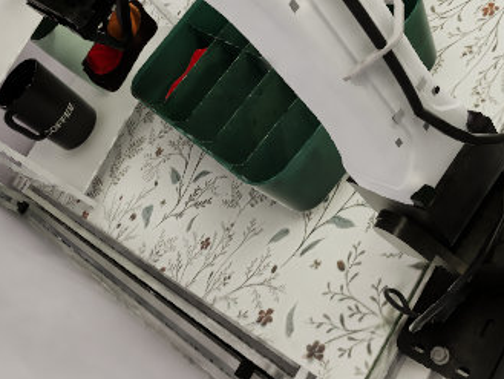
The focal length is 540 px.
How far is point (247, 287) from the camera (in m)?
0.541
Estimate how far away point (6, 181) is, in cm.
95.9
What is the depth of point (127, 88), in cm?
78.5
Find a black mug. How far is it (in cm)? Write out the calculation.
Position in the image: (77, 118)
Opposite edges: (6, 80), (82, 142)
Apparent span = sqrt((82 - 6)^2 + (142 - 80)^2) = 98 px
Real span: about 13.5 cm
Depth = focal length * real span / apparent span = 540 * 13.5 / 98 = 74.4 cm
